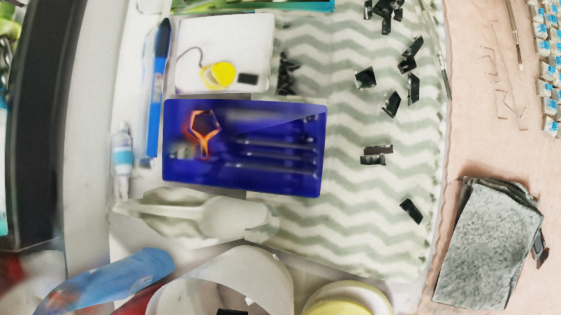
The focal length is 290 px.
At its longest, the blue screwdriver case near (219, 158) measures roughly 12.7 centimeters.
The estimated width of the blue screwdriver case near (219, 158) is 6.8 centimeters.
The camera is separated from the white flat box by 21.1 centimeters.
